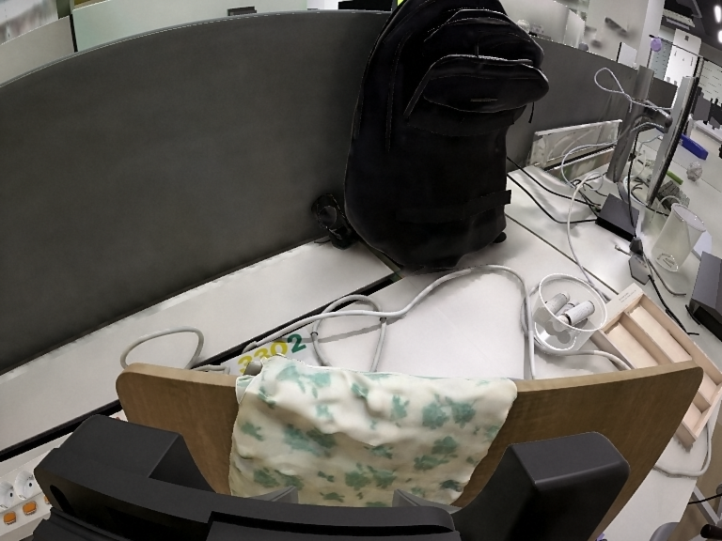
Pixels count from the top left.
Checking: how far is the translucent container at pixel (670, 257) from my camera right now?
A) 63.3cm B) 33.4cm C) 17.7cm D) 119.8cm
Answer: A) 63.3cm
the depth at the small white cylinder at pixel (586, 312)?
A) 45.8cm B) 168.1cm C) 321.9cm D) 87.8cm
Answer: A) 45.8cm
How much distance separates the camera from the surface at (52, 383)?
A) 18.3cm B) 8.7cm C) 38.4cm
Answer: C) 38.4cm
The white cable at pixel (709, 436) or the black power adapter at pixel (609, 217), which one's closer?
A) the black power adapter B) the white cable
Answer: B) the white cable
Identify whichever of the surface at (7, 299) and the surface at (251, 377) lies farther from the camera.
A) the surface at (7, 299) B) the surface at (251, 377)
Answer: A) the surface at (7, 299)
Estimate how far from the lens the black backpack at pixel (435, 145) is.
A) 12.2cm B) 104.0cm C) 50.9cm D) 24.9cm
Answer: C) 50.9cm
